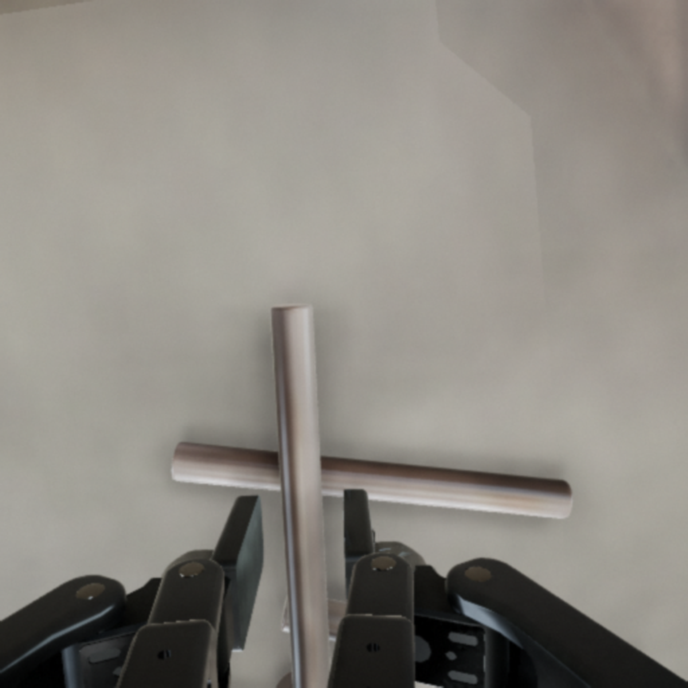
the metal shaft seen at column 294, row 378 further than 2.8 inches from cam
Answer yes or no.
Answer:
yes
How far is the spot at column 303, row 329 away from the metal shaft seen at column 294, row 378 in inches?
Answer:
around 0.5 inches
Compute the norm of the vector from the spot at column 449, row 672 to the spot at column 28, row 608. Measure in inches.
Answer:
around 3.1 inches
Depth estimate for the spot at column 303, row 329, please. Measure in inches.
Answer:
around 6.2 inches
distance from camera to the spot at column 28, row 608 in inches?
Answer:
around 4.1 inches
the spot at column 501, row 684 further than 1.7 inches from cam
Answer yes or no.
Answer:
yes
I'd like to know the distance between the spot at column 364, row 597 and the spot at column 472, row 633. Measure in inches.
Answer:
around 0.8 inches
